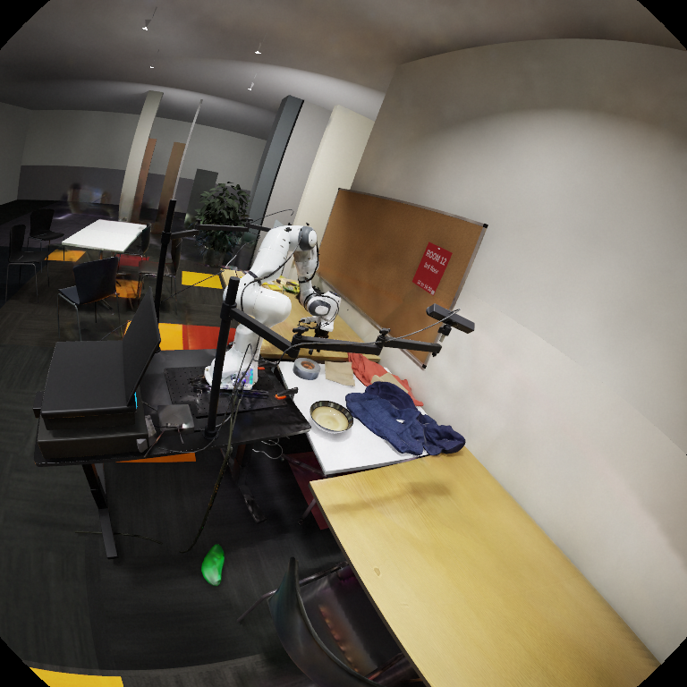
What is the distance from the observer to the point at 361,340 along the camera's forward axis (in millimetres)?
2342

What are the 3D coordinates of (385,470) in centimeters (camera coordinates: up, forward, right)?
(-52.4, 120.0, 17.5)

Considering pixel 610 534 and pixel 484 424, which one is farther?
pixel 484 424

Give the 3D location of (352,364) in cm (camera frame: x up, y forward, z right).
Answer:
(-12.6, 186.4, 5.6)

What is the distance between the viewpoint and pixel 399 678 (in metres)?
0.832

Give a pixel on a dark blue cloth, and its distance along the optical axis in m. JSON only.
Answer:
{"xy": [391, 411], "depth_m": 1.465}

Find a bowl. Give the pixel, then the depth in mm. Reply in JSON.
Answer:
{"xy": [330, 411], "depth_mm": 1411}

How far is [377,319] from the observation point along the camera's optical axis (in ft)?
7.230

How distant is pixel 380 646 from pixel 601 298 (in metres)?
1.566

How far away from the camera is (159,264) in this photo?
3.465 feet

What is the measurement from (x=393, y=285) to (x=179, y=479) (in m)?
1.845

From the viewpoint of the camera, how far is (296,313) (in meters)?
2.384

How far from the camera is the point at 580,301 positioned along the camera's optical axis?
104.5 centimetres

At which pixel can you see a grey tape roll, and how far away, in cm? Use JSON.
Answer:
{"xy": [311, 372], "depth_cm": 161.2}

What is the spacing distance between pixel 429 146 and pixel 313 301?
1.421m

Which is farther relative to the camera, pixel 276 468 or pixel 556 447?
pixel 276 468

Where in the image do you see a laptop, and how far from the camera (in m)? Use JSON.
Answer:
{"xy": [71, 393], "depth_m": 0.641}

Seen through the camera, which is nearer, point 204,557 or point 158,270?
point 158,270

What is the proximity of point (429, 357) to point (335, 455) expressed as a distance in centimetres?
86.9

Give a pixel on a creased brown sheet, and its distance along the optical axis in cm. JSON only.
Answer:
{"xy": [332, 374], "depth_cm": 175.4}

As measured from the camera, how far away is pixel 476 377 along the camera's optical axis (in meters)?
1.502

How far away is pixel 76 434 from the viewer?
627mm
